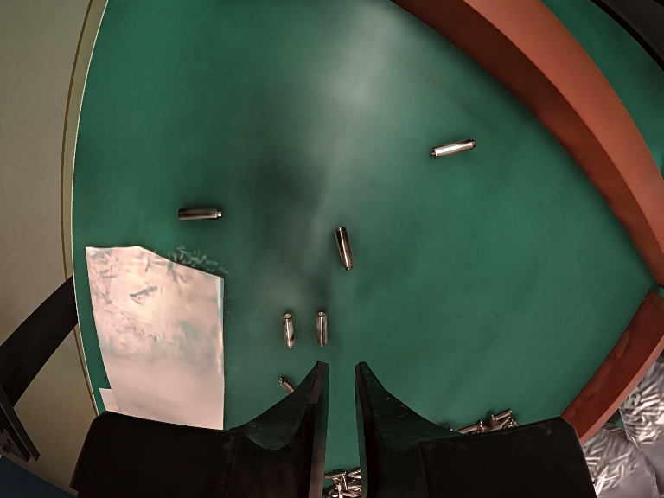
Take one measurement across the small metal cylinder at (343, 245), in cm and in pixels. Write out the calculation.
True size ≈ 2.1 cm
Opposite edges: (339, 227), (349, 270)
Size in pixels = √((349 - 339)² + (270 - 227)²) = 44 px
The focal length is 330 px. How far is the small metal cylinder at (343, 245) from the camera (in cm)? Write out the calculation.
Depth = focal length · true size / size in pixels = 330 · 2.1 / 44 = 15.8 cm
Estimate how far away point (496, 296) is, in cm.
17.6
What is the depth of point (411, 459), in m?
0.033
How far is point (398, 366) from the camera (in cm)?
19.2
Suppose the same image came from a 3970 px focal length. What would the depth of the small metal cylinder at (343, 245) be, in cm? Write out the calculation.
Depth = focal length · true size / size in pixels = 3970 · 2.1 / 44 = 189.5 cm
